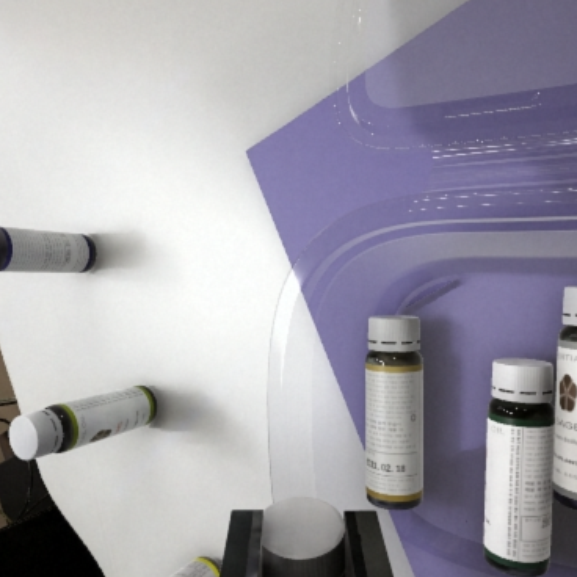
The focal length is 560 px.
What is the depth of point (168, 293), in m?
0.31
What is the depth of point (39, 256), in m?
0.30
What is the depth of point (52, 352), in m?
0.36
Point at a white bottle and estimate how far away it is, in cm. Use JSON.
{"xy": [57, 245], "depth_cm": 30.9}
